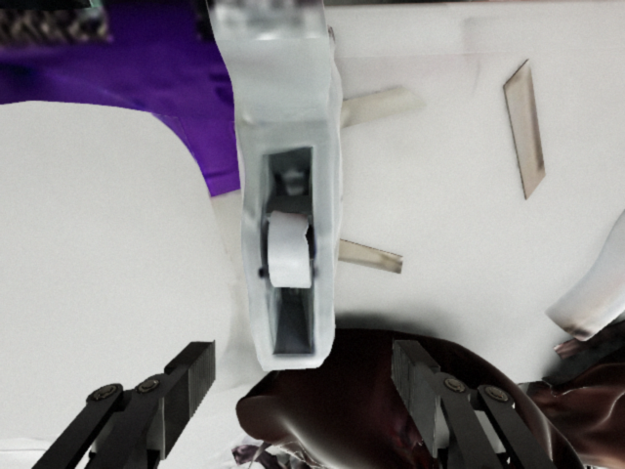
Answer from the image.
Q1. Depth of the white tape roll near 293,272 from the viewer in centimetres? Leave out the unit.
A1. 12.3

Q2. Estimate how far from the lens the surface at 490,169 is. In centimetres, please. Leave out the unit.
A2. 19.7

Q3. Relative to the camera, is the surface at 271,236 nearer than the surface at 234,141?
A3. yes

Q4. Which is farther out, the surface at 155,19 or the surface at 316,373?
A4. surface at 316,373

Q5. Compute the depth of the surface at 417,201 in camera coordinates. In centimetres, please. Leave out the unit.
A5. 20.5

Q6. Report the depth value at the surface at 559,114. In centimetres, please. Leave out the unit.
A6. 18.2

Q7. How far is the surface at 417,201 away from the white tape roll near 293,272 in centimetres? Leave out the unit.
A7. 14.5

